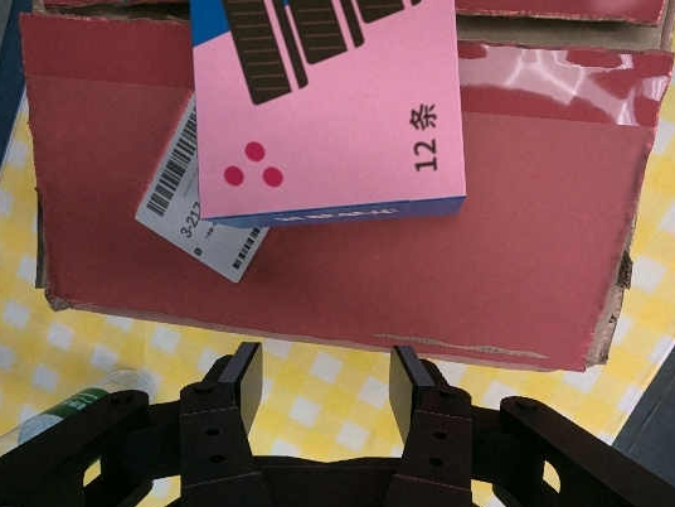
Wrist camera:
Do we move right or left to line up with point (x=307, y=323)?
left
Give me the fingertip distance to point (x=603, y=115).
16.4 centimeters
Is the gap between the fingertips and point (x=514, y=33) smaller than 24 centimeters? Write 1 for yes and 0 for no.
1
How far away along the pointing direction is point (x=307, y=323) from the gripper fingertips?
9.2 centimeters
